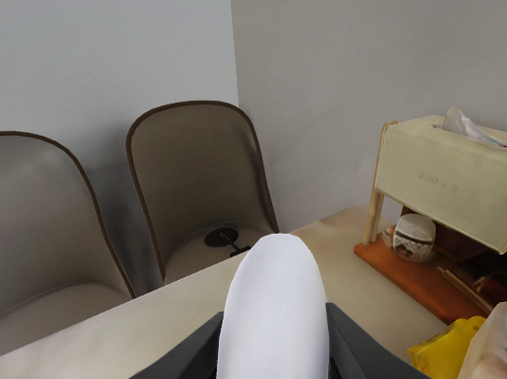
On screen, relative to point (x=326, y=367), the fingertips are higher.
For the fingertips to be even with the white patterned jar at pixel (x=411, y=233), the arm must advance 14.4 inches.
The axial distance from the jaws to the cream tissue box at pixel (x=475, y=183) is 9.6 inches.
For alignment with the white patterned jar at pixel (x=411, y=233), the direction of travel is right.
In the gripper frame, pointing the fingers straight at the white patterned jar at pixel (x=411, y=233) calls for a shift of 8.2 inches to the right and 5.2 inches down.
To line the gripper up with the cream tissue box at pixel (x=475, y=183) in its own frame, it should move 8.6 inches to the right and 0.6 inches down.
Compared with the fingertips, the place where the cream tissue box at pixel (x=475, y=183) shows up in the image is higher.
